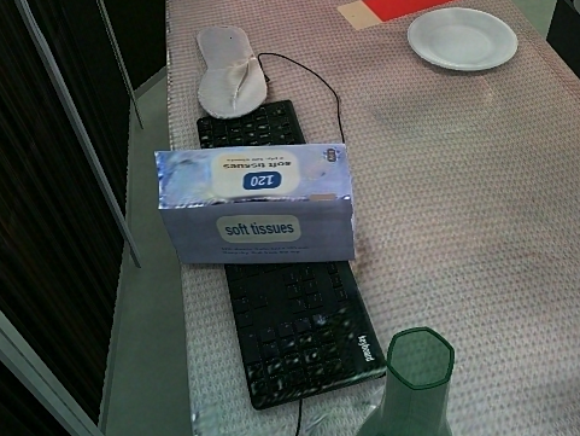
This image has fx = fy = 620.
The distance from the camera to the white plate located at x=484, y=44 is 39.0 in.
Straight-line distance, the red bookmark located at x=409, y=3 to the spot at pixel x=33, y=215: 27.6 in.
The segment joining the spot at pixel x=52, y=320 and the white plate located at x=484, y=44 has a length of 34.4 in.
The estimated depth of the spot at pixel x=515, y=53 from the camera is 38.3 in.
Of the spot at pixel x=507, y=27 and the black keyboard located at x=334, y=344, the one sitting further away is the spot at pixel x=507, y=27.
